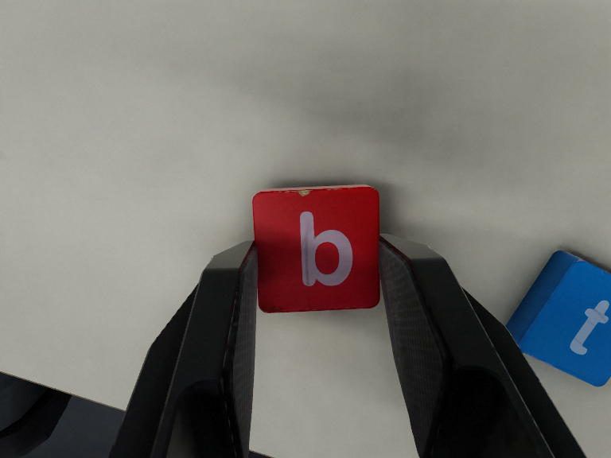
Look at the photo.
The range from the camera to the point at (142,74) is 10.7 centimetres.
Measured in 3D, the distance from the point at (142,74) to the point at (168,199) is 3.4 centimetres.
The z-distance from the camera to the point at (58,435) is 103.2 centimetres.
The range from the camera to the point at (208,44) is 10.6 centimetres.
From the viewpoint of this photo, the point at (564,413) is 13.5 centimetres away.
